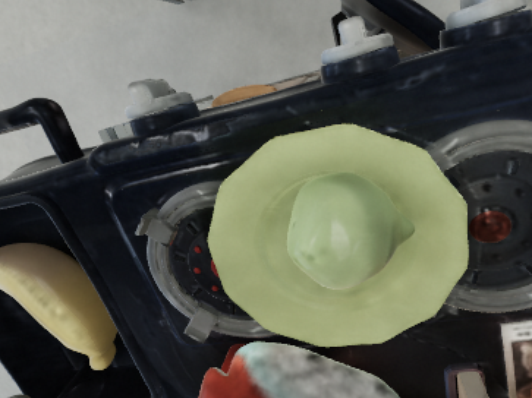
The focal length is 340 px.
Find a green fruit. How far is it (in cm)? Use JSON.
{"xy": [352, 218], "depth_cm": 9.5}
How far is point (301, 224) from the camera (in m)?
0.100
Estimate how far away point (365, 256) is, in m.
0.095
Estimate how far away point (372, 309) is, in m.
0.140
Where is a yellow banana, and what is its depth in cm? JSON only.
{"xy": [78, 303], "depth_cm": 18.0}
